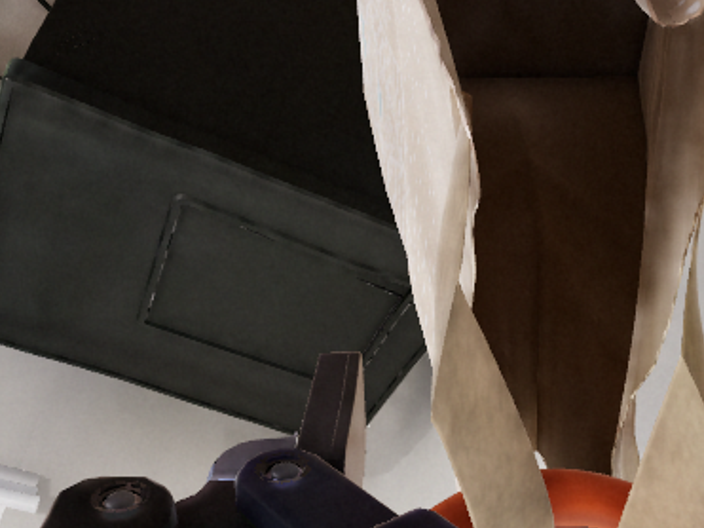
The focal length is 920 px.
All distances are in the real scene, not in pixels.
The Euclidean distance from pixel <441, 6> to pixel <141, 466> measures 111 centimetres.
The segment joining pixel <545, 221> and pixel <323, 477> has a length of 33 centimetres.
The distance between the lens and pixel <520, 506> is 19 centimetres.
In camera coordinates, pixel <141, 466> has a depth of 149 centimetres.
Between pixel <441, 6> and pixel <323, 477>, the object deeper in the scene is pixel <441, 6>.
